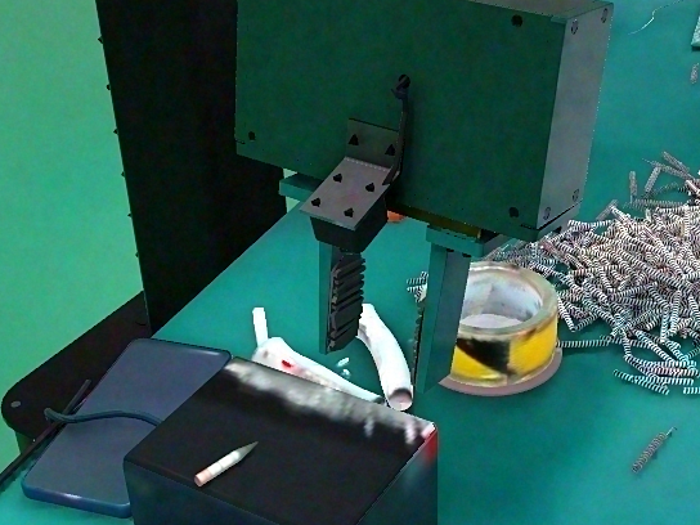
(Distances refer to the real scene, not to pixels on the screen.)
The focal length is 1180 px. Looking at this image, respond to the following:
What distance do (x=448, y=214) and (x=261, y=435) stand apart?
0.223 meters

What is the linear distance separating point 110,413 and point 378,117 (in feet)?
1.219

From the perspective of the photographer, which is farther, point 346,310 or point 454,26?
point 346,310

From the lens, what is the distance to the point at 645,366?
2.732 feet

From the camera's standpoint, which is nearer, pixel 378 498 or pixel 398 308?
pixel 378 498

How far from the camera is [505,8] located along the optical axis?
43.4 cm

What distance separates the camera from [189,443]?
2.107ft

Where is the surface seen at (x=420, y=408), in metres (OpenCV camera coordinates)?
(0.048, 0.101, 0.809)

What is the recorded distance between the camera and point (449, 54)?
1.487 ft

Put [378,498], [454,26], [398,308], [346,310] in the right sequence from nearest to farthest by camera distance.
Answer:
1. [454,26]
2. [346,310]
3. [378,498]
4. [398,308]

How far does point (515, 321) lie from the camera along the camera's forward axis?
87.6 cm

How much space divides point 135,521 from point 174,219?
71.1 cm

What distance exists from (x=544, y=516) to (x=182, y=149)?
692 millimetres

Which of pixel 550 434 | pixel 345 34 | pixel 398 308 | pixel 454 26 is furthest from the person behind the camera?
pixel 398 308

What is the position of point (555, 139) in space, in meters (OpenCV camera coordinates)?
(0.077, -0.046, 0.446)

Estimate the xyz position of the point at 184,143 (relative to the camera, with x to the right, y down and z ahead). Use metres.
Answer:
(-0.178, -0.128, 1.267)

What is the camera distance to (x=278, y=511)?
594 millimetres

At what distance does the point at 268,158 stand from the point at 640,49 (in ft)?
2.975

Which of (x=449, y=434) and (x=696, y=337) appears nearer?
(x=449, y=434)

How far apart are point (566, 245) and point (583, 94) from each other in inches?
20.53

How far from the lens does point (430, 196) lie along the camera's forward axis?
18.83 inches

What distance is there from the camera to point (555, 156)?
450 millimetres

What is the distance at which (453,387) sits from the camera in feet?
2.701
